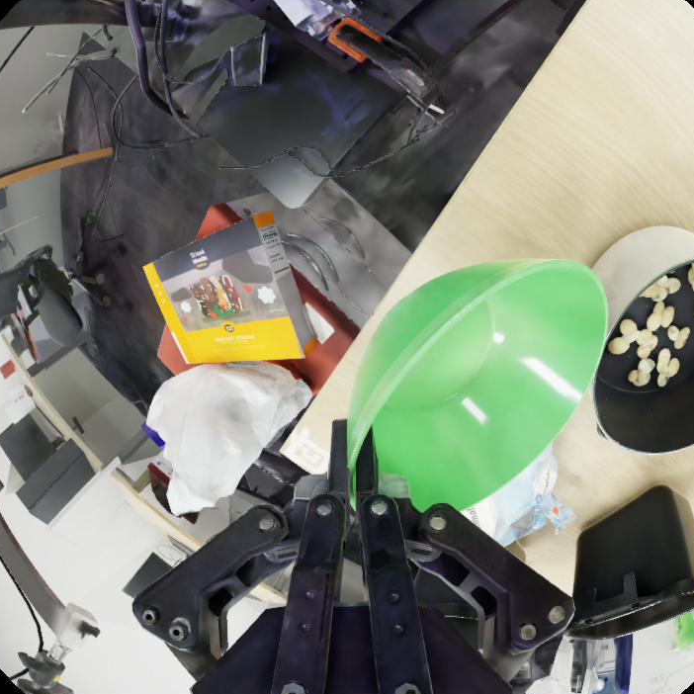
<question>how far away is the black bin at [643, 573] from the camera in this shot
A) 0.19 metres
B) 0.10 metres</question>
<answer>A)</answer>
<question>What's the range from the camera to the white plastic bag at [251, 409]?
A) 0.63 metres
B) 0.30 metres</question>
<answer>A)</answer>
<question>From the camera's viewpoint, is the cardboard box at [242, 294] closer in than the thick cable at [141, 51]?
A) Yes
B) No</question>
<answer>B)</answer>
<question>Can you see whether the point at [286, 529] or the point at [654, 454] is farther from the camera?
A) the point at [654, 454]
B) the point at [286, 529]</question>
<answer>A)</answer>
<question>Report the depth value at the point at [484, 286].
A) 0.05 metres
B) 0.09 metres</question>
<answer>B)</answer>
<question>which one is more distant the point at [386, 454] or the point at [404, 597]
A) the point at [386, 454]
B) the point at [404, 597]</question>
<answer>A)</answer>
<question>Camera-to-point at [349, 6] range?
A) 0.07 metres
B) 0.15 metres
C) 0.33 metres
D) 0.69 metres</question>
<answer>B)</answer>
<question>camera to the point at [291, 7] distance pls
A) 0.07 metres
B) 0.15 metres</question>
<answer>B)</answer>
